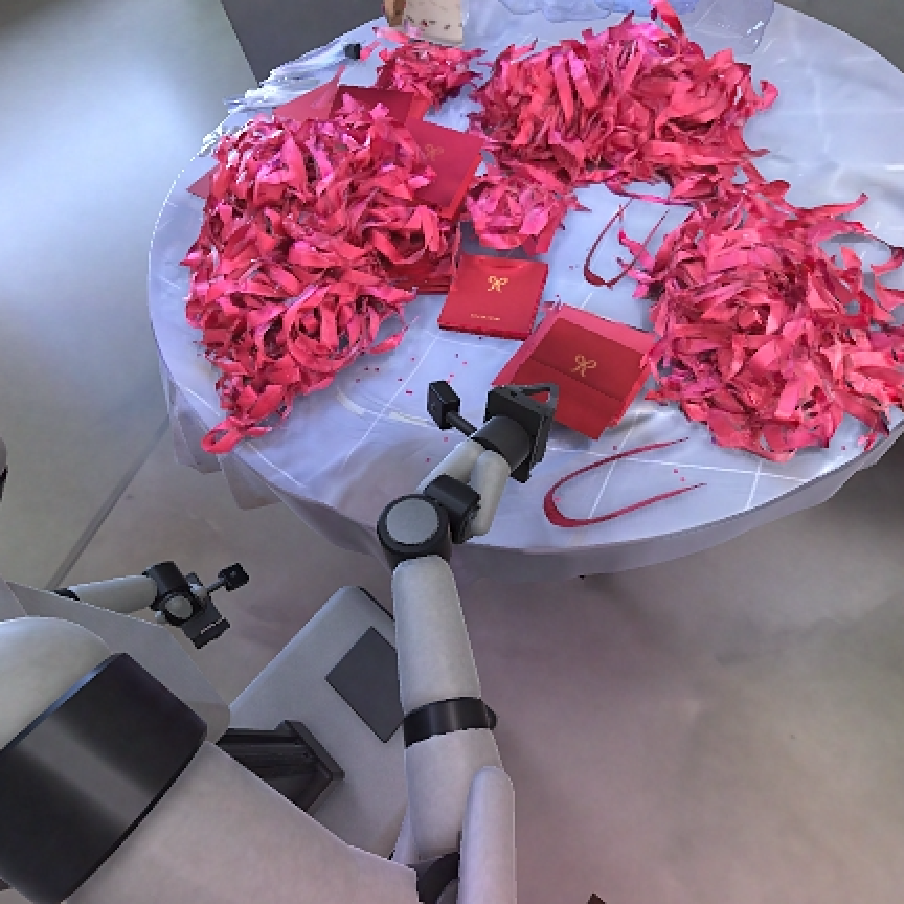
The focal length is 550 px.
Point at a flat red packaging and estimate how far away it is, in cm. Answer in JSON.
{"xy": [576, 352], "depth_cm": 73.5}
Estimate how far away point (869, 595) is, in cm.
136.5
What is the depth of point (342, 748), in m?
1.163
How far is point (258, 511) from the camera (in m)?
1.680
